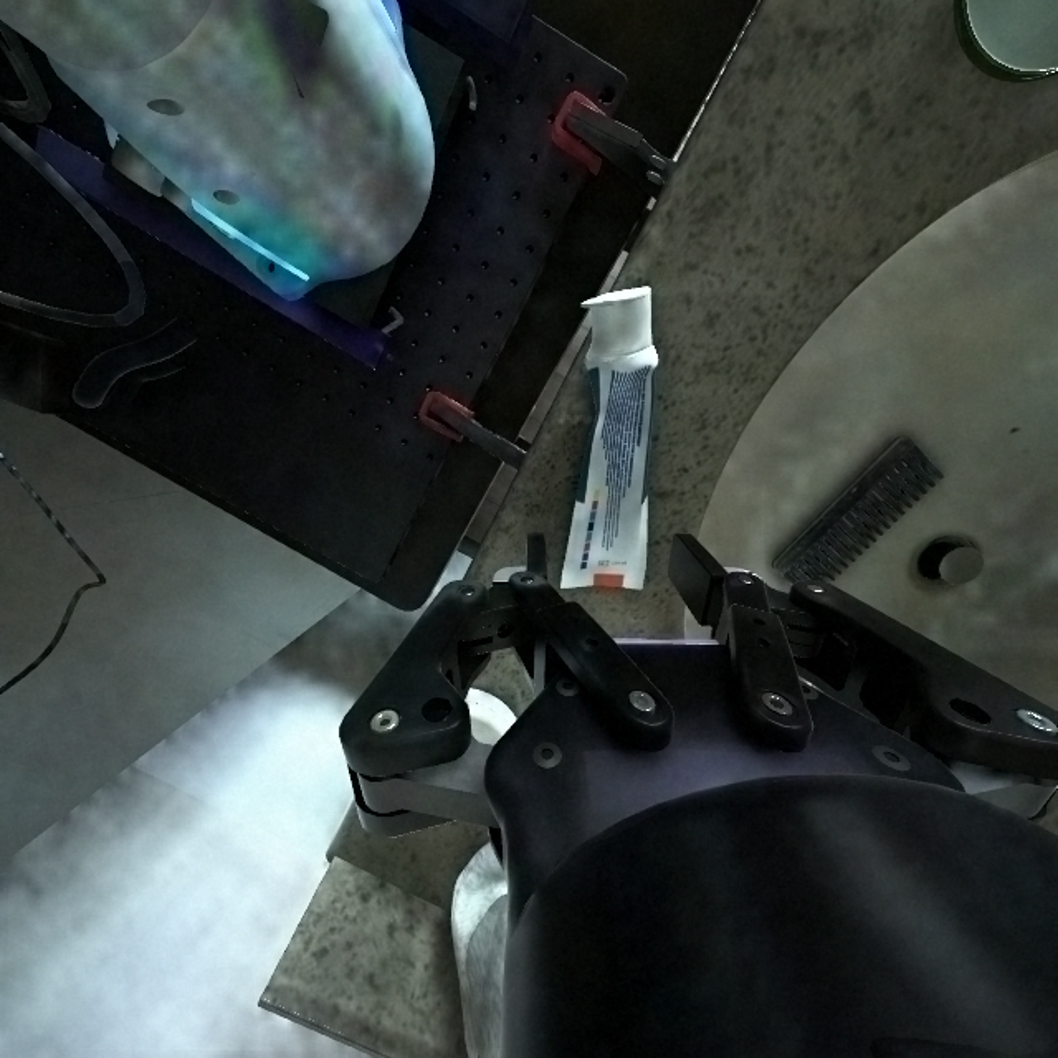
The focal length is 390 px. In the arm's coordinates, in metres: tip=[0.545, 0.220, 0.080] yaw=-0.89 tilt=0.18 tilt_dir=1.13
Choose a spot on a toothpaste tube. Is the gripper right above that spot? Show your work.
Toothpaste tube: at (595, 531)
Spot straight below the gripper: (595, 522)
Gap right in the image ≈ 0.000 m
Gap up in the image ≈ -0.005 m
Image right, in the arm's axes = (cos(yaw), sin(yaw)) = (cos(-0.89), sin(-0.89)) = (0.629, -0.777)
Image up, in the arm's axes = (-sin(yaw), cos(yaw)) = (0.777, 0.629)
Move = gap right * image right + gap up * image up = 0.000 * (0.629, -0.777) + (-0.005) * (0.777, 0.629) = (-0.004, -0.003) m
Goal = tip + move = (0.545, 0.220) + (-0.004, -0.003) = (0.541, 0.217) m
Distance to move = sqrt((-0.004)^2 + (-0.003)^2) = 0.005 m
Lined up (within 0.02 m)? 0.005 < 0.02, so yes
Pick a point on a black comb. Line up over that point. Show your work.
Black comb: at (872, 476)
Spot straight below the gripper: (595, 522)
Gap right in the image ≈ 0.247 m
Gap up in the image ≈ 0.015 m
Image right, in the arm's axes = (cos(yaw), sin(yaw)) = (cos(-0.89), sin(-0.89)) = (0.629, -0.777)
Image up, in the arm's axes = (-sin(yaw), cos(yaw)) = (0.777, 0.629)
Move = gap right * image right + gap up * image up = 0.247 * (0.629, -0.777) + 0.015 * (0.777, 0.629) = (0.167, -0.182) m
Goal = tip + move = (0.545, 0.220) + (0.167, -0.182) = (0.712, 0.038) m
Distance to move = sqrt(0.167^2 + (-0.182)^2) = 0.247 m
Lined up before moving (within 0.02 m)? 0.247 >= 0.02, so no
